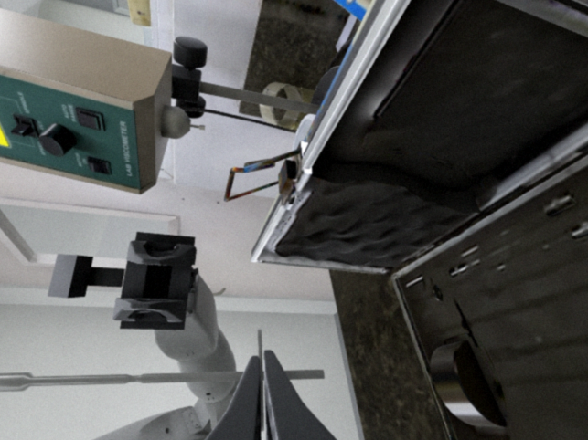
(1) Estimate the sideways and vertical offset of the short silver cylinder at pixel x=465, y=386 from the gripper's line of sight.
Solution: Right: 127 millimeters, down: 64 millimeters
(2) What is the depth value of the short silver cylinder at pixel x=465, y=386?
Solution: 165 millimeters
